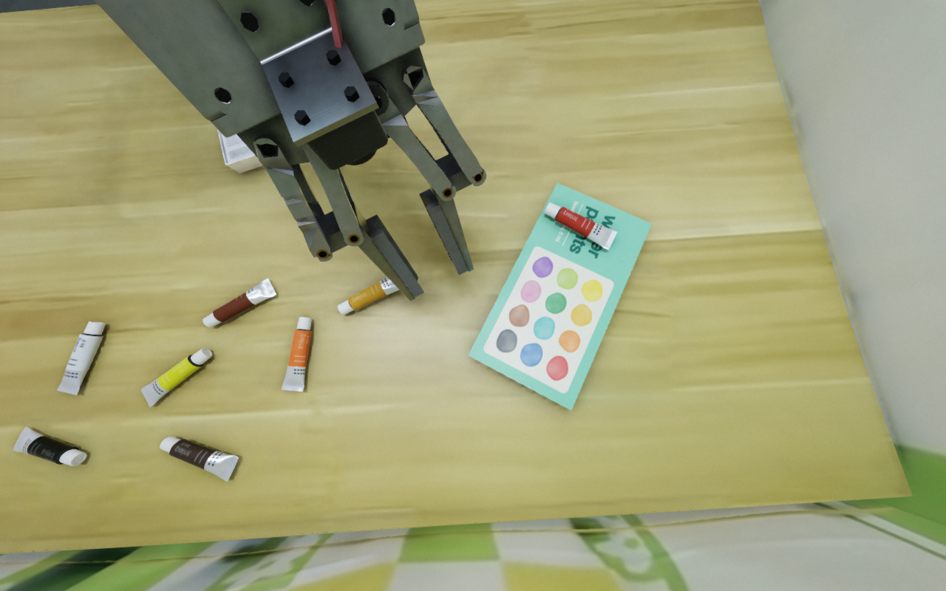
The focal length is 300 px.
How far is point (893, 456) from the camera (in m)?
0.24
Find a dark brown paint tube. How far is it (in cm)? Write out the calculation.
Pixel: (184, 452)
Edge pixels: (175, 443), (233, 469)
Span in the image = sqrt((233 - 175)**2 + (469 - 443)**2) = 64 px
Physical span ~ 5.2 cm
Depth = focal length * physical span / span in the image = 300 * 5.2 / 64 = 24.4 cm
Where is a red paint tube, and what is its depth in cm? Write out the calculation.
Pixel: (565, 218)
Edge pixels: (557, 213), (612, 241)
Span in the image = sqrt((612 - 557)**2 + (241 - 213)**2) = 62 px
Physical span ~ 5.3 cm
Depth = focal length * physical span / span in the image = 300 * 5.3 / 62 = 25.6 cm
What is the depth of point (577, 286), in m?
0.26
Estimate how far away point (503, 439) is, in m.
0.25
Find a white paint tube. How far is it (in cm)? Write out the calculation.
Pixel: (83, 346)
Edge pixels: (66, 392), (91, 334)
Span in the image = sqrt((91 - 66)**2 + (392 - 334)**2) = 63 px
Physical span ~ 5.4 cm
Depth = focal length * physical span / span in the image = 300 * 5.4 / 63 = 25.7 cm
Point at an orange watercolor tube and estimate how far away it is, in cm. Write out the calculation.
Pixel: (297, 378)
Edge pixels: (292, 390), (301, 328)
Span in the image = sqrt((301 - 292)**2 + (390 - 328)**2) = 63 px
Physical span ~ 5.4 cm
Depth = focal length * physical span / span in the image = 300 * 5.4 / 63 = 25.7 cm
